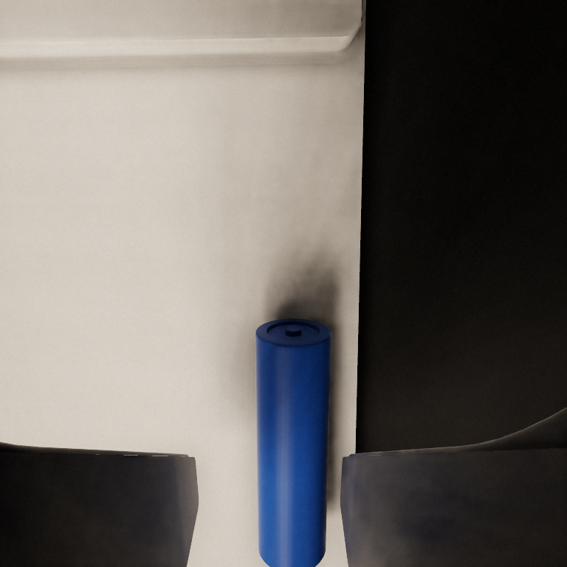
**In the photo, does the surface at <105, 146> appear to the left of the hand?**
yep

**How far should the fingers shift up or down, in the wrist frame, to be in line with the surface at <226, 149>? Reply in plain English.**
2.3 in up.

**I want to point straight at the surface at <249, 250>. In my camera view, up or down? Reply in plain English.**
Move the hand up.

